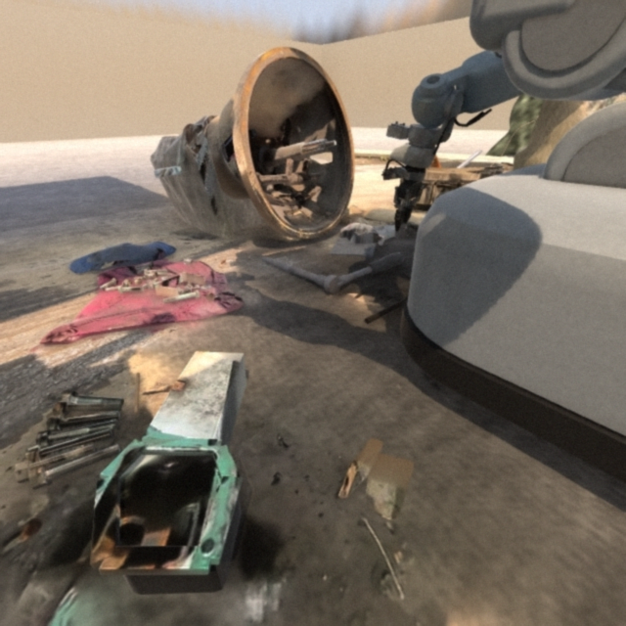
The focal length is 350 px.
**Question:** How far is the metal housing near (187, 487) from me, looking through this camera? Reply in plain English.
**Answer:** Around 30.4 cm.

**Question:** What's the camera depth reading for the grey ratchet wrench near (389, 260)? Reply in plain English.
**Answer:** Around 88.8 cm.

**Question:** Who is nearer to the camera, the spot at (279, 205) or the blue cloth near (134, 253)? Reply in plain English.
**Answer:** The blue cloth near (134, 253) is in front.

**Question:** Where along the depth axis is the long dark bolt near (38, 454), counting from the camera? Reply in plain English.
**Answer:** It's 38.4 cm away.

